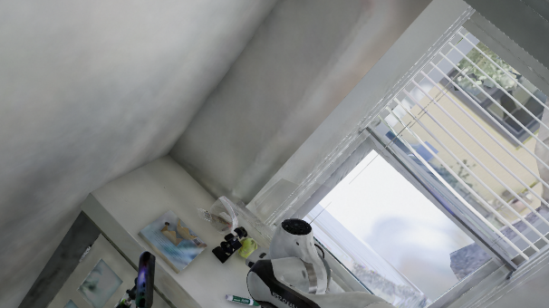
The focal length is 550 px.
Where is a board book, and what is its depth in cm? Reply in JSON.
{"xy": [155, 237], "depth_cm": 155.3}
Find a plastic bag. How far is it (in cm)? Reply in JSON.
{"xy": [225, 215], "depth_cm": 173.1}
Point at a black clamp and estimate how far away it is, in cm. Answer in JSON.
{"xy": [228, 246], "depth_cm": 167.6}
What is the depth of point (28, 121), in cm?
97.2
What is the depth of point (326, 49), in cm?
162.6
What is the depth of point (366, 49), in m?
1.579
